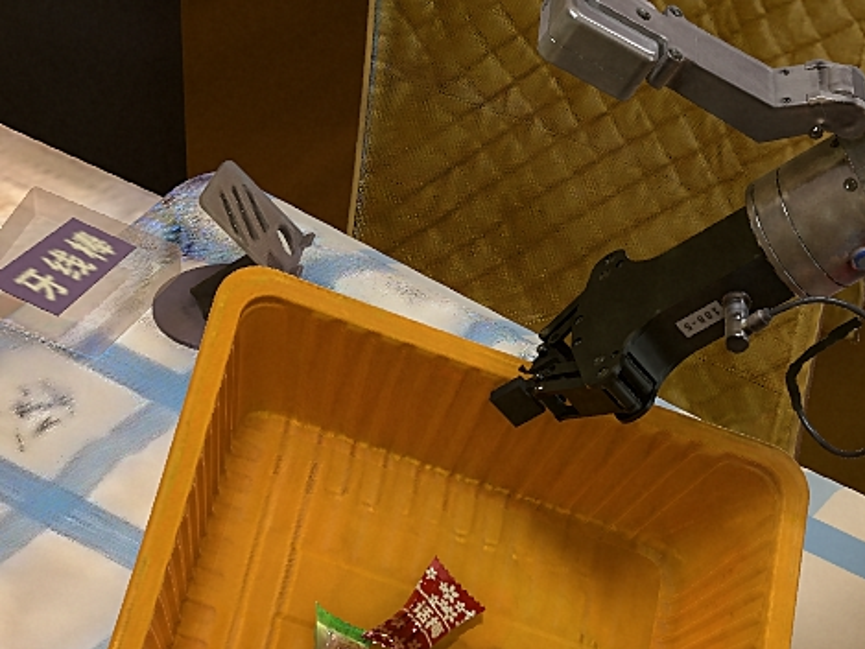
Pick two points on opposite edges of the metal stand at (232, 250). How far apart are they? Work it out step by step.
Real span ≈ 10.3 cm
Opposite edges: (161, 331), (274, 204)
Span in pixels = sqrt((274 - 161)^2 + (331 - 204)^2) = 170 px
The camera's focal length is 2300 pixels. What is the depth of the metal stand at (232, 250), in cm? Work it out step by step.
Depth = focal length * real span / span in pixels = 2300 * 10.3 / 170 = 139.4 cm
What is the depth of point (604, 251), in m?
1.836
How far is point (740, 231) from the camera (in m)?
0.950
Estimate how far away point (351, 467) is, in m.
1.021
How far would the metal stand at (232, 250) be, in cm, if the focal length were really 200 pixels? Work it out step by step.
Depth = focal length * real span / span in pixels = 200 * 10.3 / 170 = 12.1 cm
